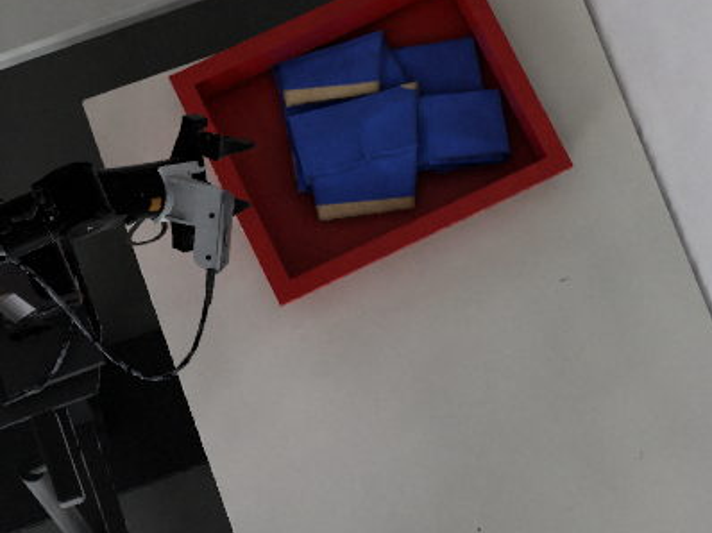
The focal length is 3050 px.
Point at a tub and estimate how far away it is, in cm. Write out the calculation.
Position in the image: (276, 213)
Edge pixels: (316, 8), (426, 237)
Size in pixels = sqrt((426 - 316)**2 + (237 - 8)**2) = 254 px
True size ~ 29.6 cm
Distance from the camera = focal length * true size / size in pixels = 3050 * 29.6 / 254 = 355.4 cm
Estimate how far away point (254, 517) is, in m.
3.373
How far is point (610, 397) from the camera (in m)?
3.427
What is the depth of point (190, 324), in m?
3.432
